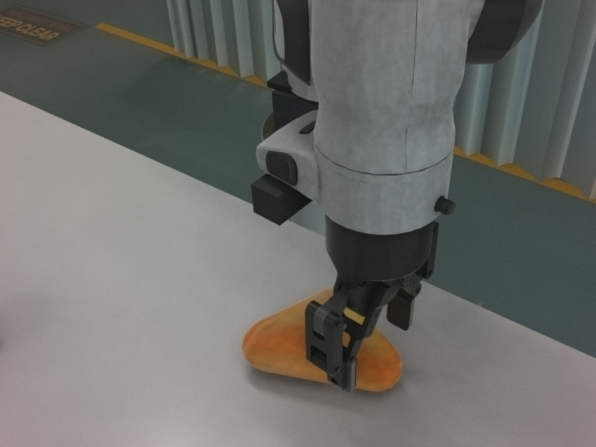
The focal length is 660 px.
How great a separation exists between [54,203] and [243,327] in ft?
1.048

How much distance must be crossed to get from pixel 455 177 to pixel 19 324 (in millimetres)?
1798

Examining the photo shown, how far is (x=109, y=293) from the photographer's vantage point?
68.0cm

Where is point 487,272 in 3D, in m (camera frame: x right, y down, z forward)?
(0.538, 0.139, 1.878)

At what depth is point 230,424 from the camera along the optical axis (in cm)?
55.4

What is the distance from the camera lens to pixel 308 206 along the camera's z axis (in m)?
1.098

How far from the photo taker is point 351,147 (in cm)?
38.2

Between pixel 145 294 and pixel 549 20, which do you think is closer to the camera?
pixel 145 294

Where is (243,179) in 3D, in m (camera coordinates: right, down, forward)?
(-0.188, -0.150, 2.276)

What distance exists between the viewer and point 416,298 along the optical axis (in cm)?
65.6

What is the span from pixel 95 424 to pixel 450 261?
1.491 metres

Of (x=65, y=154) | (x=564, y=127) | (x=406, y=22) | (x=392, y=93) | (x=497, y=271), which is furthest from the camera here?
(x=564, y=127)

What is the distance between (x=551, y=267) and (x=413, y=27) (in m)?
1.706

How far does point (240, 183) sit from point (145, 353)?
1.666 metres

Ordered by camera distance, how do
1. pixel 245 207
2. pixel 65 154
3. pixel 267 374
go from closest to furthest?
pixel 267 374
pixel 245 207
pixel 65 154

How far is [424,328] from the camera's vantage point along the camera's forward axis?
626mm

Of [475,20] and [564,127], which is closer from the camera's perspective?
[475,20]

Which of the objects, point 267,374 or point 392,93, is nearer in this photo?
point 392,93

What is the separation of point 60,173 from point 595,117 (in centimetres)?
166.9

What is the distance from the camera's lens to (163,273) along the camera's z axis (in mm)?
699

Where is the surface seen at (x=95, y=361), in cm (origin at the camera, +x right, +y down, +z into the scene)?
(-18.7, 12.7, 61.2)

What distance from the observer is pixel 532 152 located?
7.140 ft

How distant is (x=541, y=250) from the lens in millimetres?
1940
